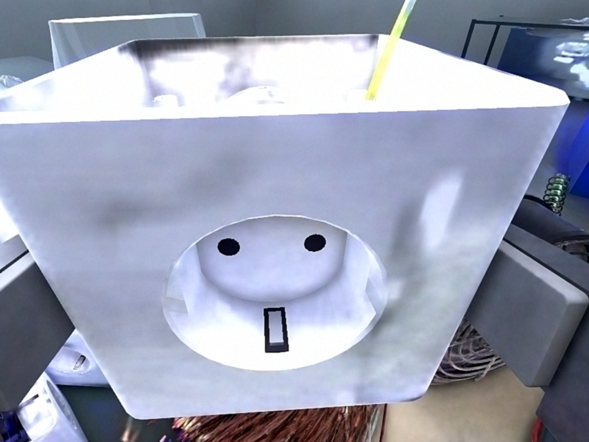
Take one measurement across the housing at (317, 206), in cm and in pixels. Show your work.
Actual size ≈ 7.4 cm
Endpoints: (52, 290), (555, 131)
Apparent size = √((555 - 52)² + (290 - 131)²) = 528 px
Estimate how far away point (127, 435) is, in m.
0.245
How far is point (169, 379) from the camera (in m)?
0.069
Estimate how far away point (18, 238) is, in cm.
5.9
